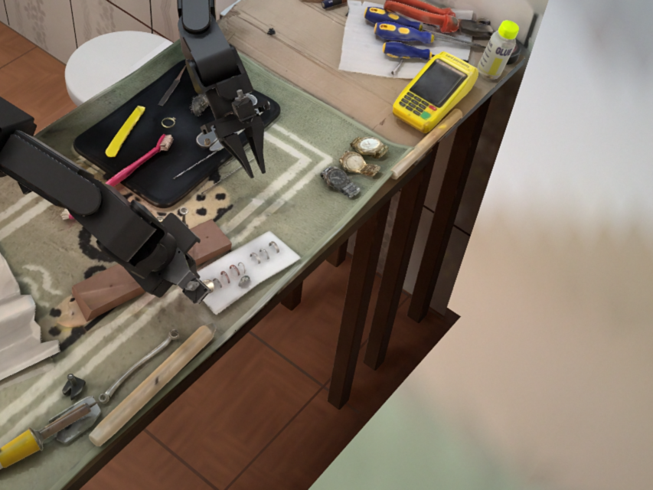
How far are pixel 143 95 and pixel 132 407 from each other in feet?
2.058

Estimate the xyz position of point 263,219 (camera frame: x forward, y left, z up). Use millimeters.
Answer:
(1495, 99, 41)

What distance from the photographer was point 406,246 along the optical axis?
1964 mm

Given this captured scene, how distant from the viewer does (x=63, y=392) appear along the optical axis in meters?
1.260

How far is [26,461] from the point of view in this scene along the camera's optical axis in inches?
47.31

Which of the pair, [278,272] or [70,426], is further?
[278,272]

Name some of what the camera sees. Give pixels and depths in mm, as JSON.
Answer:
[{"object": "glue bottle", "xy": [502, 45], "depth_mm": 1674}, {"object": "yellow card machine", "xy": [446, 85], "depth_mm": 1646}, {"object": "wooden dowel", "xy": [169, 371], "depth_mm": 1274}]

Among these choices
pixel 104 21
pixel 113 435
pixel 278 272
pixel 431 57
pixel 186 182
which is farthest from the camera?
pixel 104 21

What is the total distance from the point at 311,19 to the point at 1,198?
0.681 metres

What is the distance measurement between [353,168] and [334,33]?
1.140ft

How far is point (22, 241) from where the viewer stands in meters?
1.425

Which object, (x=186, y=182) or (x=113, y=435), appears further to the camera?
(x=186, y=182)

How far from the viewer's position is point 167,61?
1.715 metres

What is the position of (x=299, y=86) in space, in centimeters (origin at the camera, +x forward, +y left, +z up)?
(170.1, 4.8, 28.6)

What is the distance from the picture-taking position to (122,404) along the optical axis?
1.236m

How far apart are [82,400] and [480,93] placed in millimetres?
900

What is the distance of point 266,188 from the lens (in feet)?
5.040

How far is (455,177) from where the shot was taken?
2.022 metres
